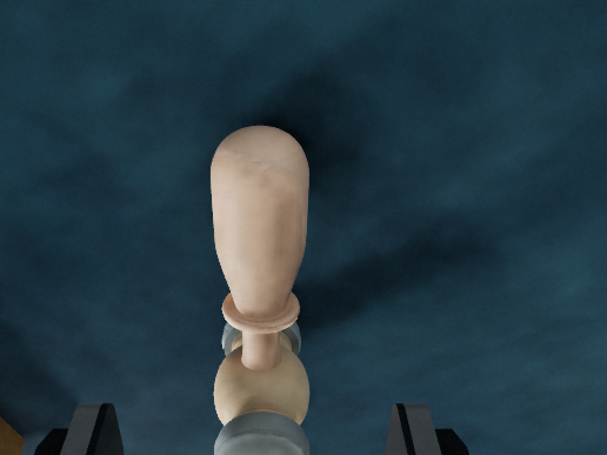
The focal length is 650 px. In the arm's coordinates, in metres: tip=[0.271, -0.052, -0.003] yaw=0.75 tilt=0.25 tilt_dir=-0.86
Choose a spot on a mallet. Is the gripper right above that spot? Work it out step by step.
Mallet: pixel (267, 428)
Going straight down, the gripper lands at: (260, 213)
Gap right in the image ≈ 0.001 m
Gap up in the image ≈ -0.062 m
Image right, in the arm's axes = (cos(yaw), sin(yaw)) = (cos(0.75), sin(0.75)) = (0.732, 0.682)
Image up, in the arm's axes = (-sin(yaw), cos(yaw)) = (-0.682, 0.732)
Move = gap right * image right + gap up * image up = 0.001 * (0.732, 0.682) + (-0.062) * (-0.682, 0.732) = (0.043, -0.045) m
Target = tip + move = (0.271, -0.052) + (0.043, -0.045) = (0.314, -0.097) m
Length of the move = sqrt(0.043^2 + (-0.045)^2) = 0.062 m
Lined up (within 0.02 m)? 0.062 >= 0.02, so no
